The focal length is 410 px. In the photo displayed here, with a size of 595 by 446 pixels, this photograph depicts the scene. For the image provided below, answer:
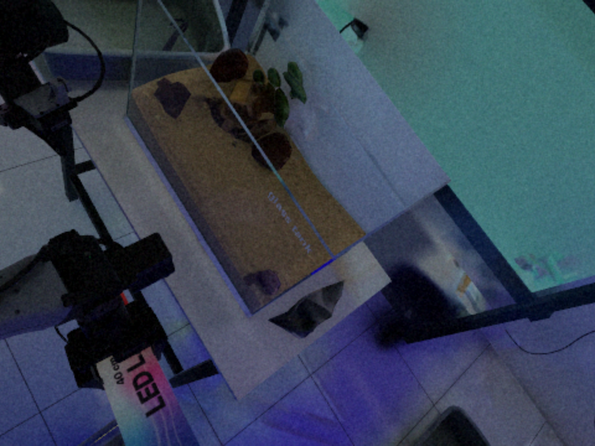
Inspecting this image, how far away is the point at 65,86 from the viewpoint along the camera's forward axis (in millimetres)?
535

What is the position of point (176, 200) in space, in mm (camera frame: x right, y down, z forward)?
(-256, -49, 851)

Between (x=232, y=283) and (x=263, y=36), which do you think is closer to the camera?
(x=232, y=283)

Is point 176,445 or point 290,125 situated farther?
point 290,125

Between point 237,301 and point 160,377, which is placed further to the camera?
point 237,301

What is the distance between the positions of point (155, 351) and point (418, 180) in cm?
52.8

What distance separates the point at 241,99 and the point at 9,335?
638 millimetres

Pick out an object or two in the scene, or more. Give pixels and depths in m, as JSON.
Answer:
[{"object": "small ornament", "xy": [260, 100], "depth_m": 0.828}]

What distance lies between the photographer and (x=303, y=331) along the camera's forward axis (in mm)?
825

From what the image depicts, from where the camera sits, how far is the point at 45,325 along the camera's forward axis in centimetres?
36.5

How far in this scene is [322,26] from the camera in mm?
767

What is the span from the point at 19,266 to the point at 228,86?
68.3 cm

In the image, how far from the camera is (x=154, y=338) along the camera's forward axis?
1.778 feet

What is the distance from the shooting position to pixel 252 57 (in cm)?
94.3

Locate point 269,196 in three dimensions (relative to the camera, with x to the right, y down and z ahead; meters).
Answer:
(-0.041, -0.039, 0.596)

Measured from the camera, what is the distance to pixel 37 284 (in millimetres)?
350

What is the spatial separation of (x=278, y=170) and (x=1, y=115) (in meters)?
0.516

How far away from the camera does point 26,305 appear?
33.7 centimetres
